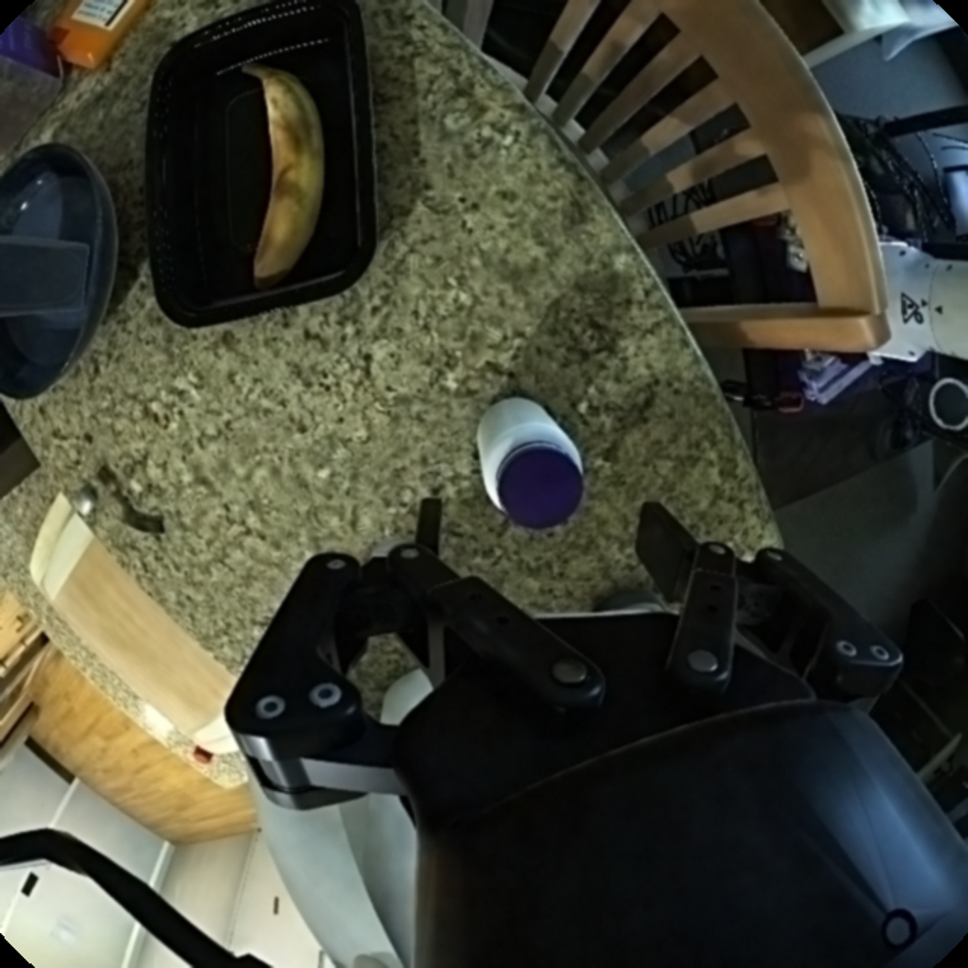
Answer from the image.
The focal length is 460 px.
Question: Tell me if the spot at pixel (484, 74) is further right than the fingers.
Answer: No

Question: Tell me if the wooden chair at (829, 217) is further right than the fingers.
Answer: Yes

Question: Tell me if the spot at pixel (241, 244) is further right than the fingers.
Answer: No

Question: Tell me if the ripe banana is further right than the fingers.
Answer: No

Question: Tell me if the spot at pixel (14, 339) is further right than the fingers.
Answer: No

Question: Compute the distance along the gripper's forward axis from the finger tips to the wooden chair at (829, 217). In inches, please. Just the number.
Answer: 3.7

Question: How far must I push the gripper forward so the fingertips line up with the ripe banana in inches? Just the number.
Answer: 4.2

